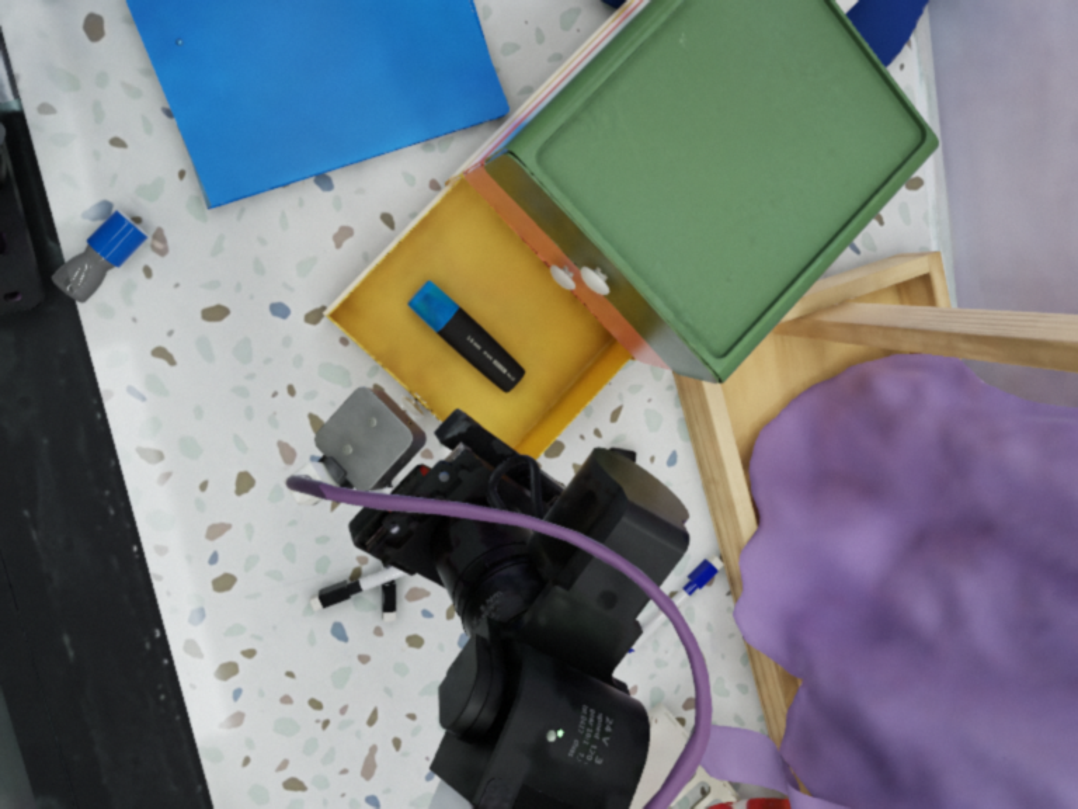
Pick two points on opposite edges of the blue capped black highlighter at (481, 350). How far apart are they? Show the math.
Actual size: about 7.3 cm
Opposite edges: (449, 320), (517, 383)
Size in the image = sqrt((517 - 449)^2 + (383 - 320)^2) = 93 px
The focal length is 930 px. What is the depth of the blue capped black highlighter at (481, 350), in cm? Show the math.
Depth = focal length * actual size / size in the image = 930 * 7.3 / 93 = 73.0 cm
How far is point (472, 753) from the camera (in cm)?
37.7
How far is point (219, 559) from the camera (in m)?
0.704
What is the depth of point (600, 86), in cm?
50.6
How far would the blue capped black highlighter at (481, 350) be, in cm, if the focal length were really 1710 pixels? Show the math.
Depth = focal length * actual size / size in the image = 1710 * 7.3 / 93 = 134.2 cm
